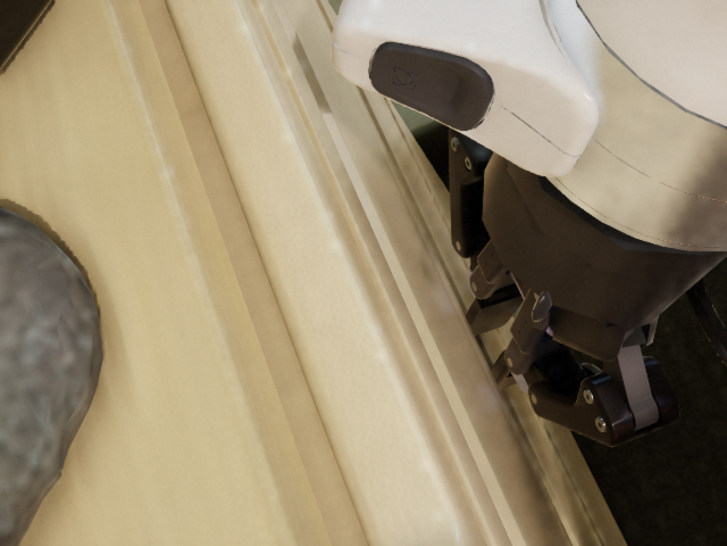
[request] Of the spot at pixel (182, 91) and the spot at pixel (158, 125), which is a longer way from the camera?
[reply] the spot at pixel (182, 91)
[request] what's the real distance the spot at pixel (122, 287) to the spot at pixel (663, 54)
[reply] 0.113 m
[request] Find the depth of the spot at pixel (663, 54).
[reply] 0.163 m
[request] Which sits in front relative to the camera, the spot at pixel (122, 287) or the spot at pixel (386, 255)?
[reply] the spot at pixel (122, 287)
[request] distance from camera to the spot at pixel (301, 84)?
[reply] 0.256 m
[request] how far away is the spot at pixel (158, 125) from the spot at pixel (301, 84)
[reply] 0.083 m
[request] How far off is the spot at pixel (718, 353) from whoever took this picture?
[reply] 0.278 m
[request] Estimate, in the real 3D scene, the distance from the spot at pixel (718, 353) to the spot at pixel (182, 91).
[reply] 0.186 m
